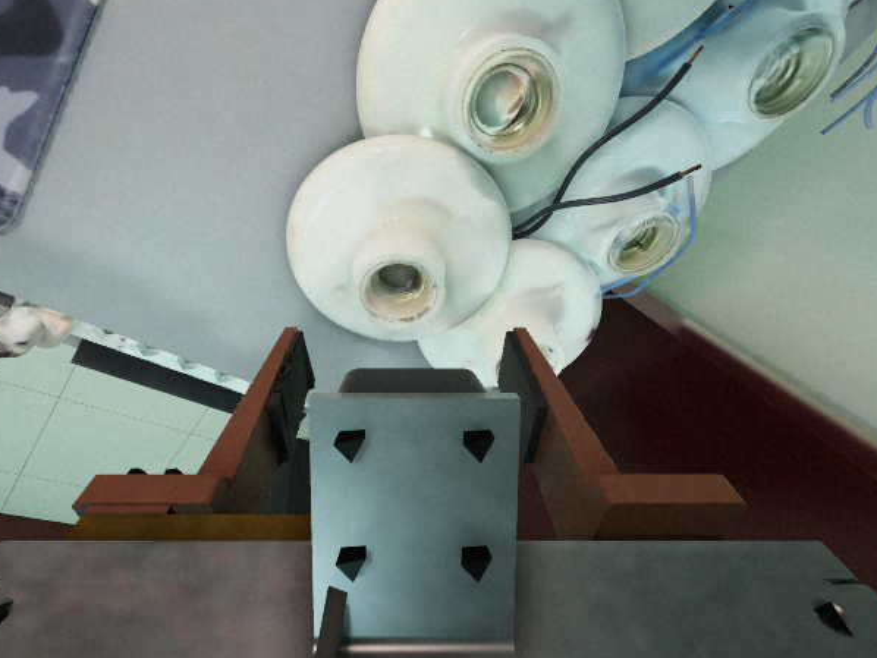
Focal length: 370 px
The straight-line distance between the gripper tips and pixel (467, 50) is 141 mm.
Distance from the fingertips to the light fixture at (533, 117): 126 mm.
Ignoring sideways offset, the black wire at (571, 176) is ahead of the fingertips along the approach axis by 101 mm.
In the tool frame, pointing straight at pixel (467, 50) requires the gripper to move up.
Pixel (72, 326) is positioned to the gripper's left.
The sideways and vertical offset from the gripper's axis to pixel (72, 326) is 233 mm left and 60 mm down.
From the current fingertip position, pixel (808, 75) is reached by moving 211 mm right, 93 mm up and 113 mm forward.
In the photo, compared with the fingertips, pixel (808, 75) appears higher.
